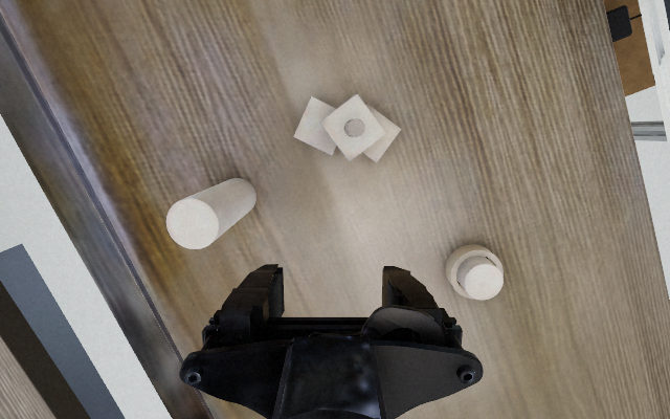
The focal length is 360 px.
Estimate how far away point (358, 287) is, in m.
0.30
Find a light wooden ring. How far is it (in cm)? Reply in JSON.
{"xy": [453, 259], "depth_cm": 28.8}
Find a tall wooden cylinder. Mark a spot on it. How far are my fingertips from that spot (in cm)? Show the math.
Where the fingertips would meet: pixel (333, 286), depth ≈ 18.5 cm
Tall wooden cylinder: pixel (205, 216), depth ≈ 20.1 cm
Forward = object depth - fingertip depth = 20.1 - 18.5 = 1.6 cm
Right of the fingertips ≈ -7.0 cm
Down from the fingertips ≈ -3.6 cm
Distance = √(forward² + right² + down²) = √(1.6² + (-7.0)² + (-3.6)²) = 8.0 cm
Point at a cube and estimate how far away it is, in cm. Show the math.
Position in the image: (357, 144)
Edges: (338, 108), (367, 147)
Apparent size = √((367 - 338)² + (147 - 108)²) = 49 px
Physical size ≈ 3.0 cm
Distance from the camera = focal length · physical size / apparent size = 360 · 3.0 / 49 = 22.0 cm
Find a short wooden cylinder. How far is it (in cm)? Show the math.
Position in the image: (482, 279)
Edges: (466, 292), (493, 264)
Apparent size = √((493 - 466)² + (292 - 264)²) = 39 px
Physical size ≈ 2.9 cm
Distance from the camera = focal length · physical size / apparent size = 360 · 2.9 / 39 = 26.8 cm
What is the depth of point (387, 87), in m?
0.27
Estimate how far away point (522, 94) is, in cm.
27.1
